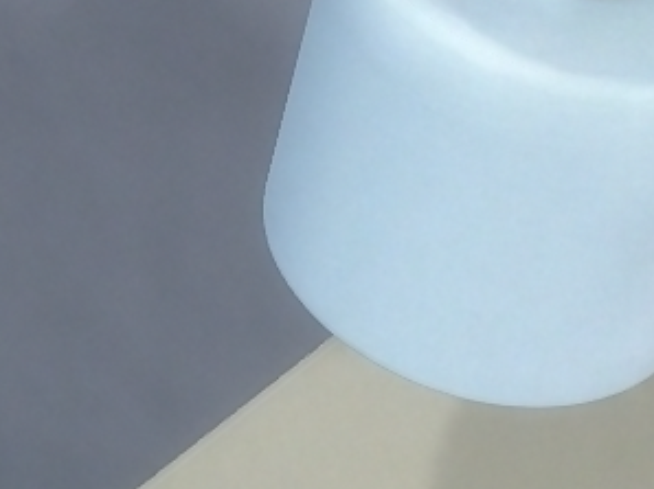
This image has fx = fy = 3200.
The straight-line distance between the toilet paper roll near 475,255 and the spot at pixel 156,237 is 3.4 feet.
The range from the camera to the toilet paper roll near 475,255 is 2.5 feet.
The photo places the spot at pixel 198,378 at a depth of 5.8 feet.
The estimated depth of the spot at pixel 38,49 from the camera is 6.0 feet.
